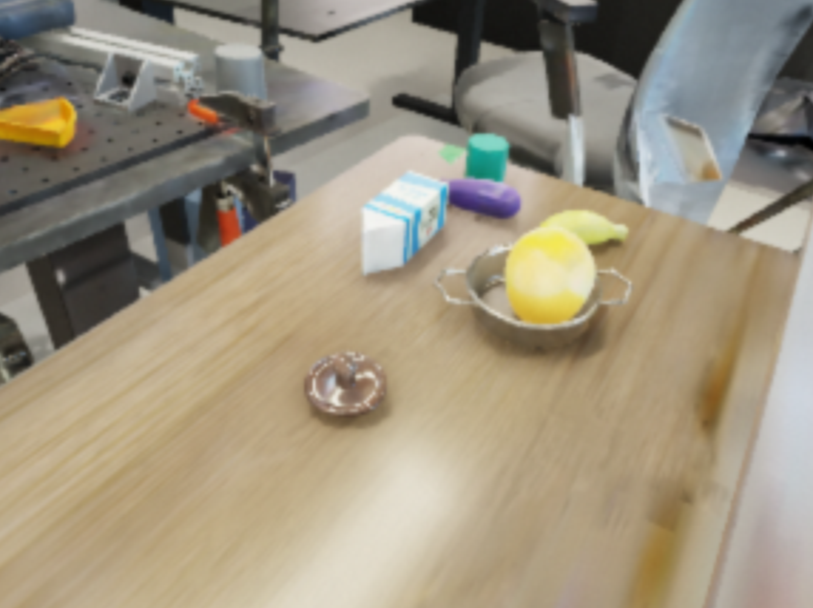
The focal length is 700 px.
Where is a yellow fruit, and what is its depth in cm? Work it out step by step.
Pixel: (544, 274)
Edge pixels: (505, 275), (594, 275)
Size in pixels = 594 − 505 = 89 px
Actual size ≈ 6.1 cm
Distance = focal length × actual size / size in pixels = 700 × 6.1 / 89 = 48.0 cm
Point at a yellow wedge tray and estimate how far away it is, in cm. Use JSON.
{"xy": [44, 123], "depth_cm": 60.6}
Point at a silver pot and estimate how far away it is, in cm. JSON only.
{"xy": [490, 277], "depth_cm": 54.1}
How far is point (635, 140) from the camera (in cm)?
109.3
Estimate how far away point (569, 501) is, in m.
0.39
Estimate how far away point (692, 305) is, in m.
0.55
